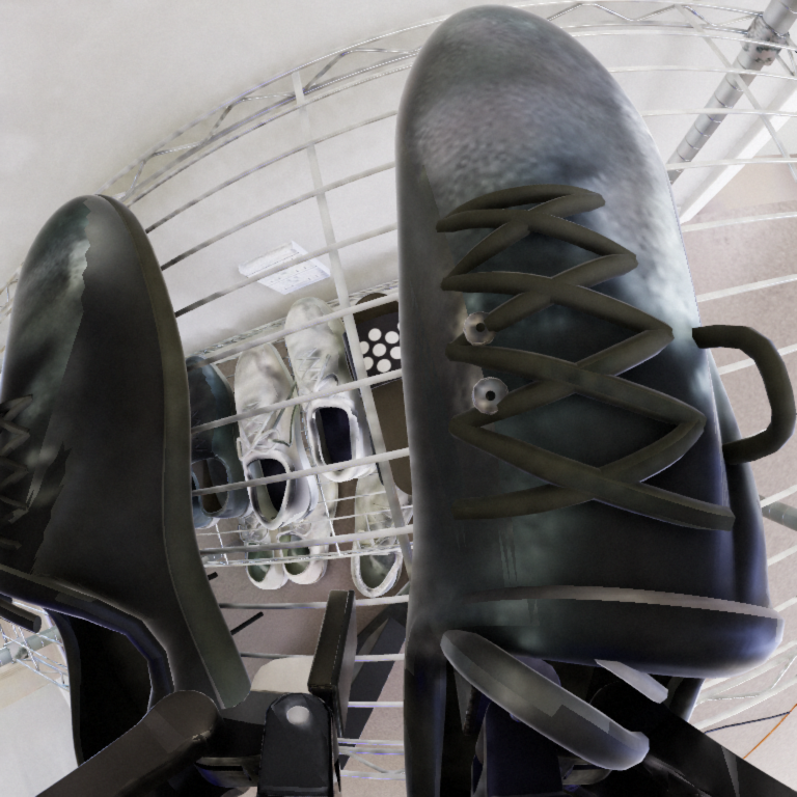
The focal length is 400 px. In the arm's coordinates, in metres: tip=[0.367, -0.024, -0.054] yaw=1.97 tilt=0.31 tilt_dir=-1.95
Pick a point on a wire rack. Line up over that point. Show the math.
Wire rack: at (404, 55)
Spot straight below the gripper: (408, 603)
Error right in the picture ~ -0.014 m
Error up in the picture ~ 0.259 m
Picture right, in the arm's axes = (cos(yaw), sin(yaw)) = (cos(1.97), sin(1.97)) = (-0.389, 0.921)
Picture up, in the arm's axes = (-sin(yaw), cos(yaw)) = (-0.921, -0.389)
Move = error right * picture right + error up * picture up = -0.014 * (-0.389, 0.921) + 0.259 * (-0.921, -0.389) = (-0.233, -0.114) m
New position = tip + move = (0.367, -0.024) + (-0.233, -0.114) = (0.134, -0.138) m
Length of the move = sqrt((-0.233)**2 + (-0.114)**2) = 0.259 m
Lined up to begin with (within 0.02 m)? 0.259 >= 0.02, so no
